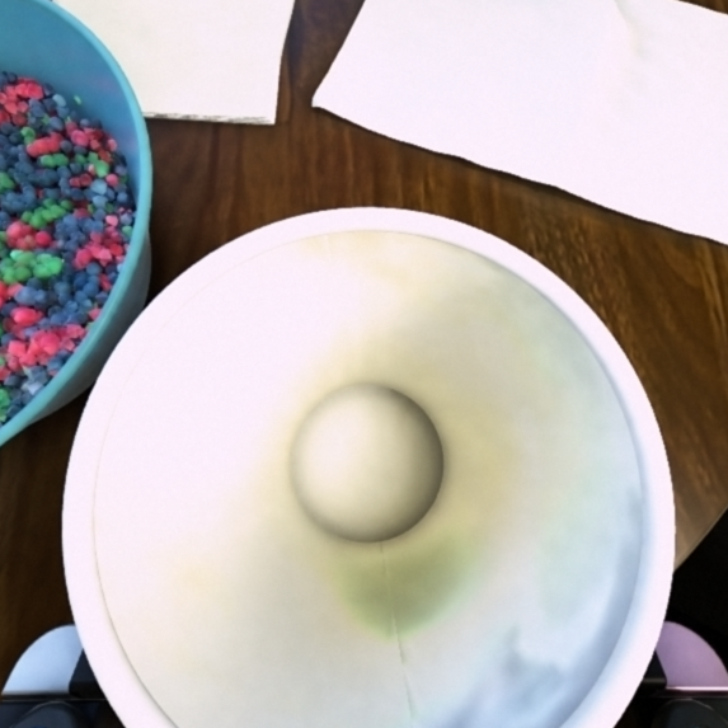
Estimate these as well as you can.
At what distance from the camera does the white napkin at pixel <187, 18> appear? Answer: 8.4in
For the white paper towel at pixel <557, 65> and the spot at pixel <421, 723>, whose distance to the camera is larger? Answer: the white paper towel at pixel <557, 65>
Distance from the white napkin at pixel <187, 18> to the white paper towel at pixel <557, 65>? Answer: 7.1in
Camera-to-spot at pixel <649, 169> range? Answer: 7.8in
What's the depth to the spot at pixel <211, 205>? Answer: 7.9in
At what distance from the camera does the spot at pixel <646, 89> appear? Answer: 8.1in
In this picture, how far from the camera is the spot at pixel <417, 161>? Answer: 8.0in
